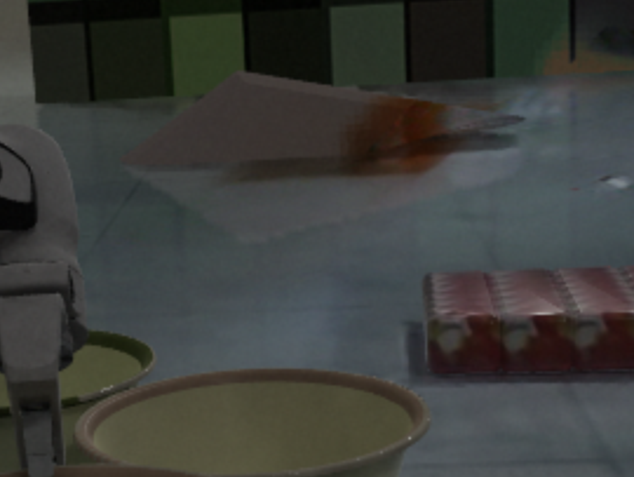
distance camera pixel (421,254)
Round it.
Roughly 296 centimeters
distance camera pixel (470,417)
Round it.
Roughly 195 centimeters
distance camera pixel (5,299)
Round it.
Roughly 106 centimeters
